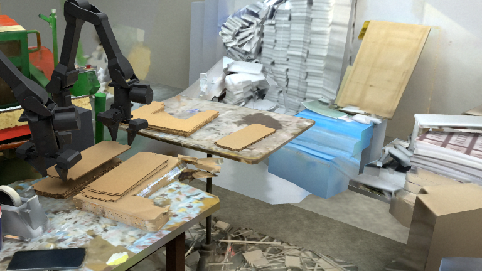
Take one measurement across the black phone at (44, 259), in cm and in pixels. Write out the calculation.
True size ≈ 16.9 cm
Opposite edges: (9, 261), (84, 258)
Size in the image = √((84 - 9)² + (261 - 258)²) = 75 px
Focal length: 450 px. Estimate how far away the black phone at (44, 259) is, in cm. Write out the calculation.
Distance from the camera = focal length × true size / size in the image = 450 × 16.9 / 75 = 101.4 cm
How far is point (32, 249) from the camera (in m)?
1.10
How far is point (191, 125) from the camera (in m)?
1.89
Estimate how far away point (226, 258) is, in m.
2.17
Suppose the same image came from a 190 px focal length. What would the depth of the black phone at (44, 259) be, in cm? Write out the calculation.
Distance from the camera = focal length × true size / size in the image = 190 × 16.9 / 75 = 42.8 cm
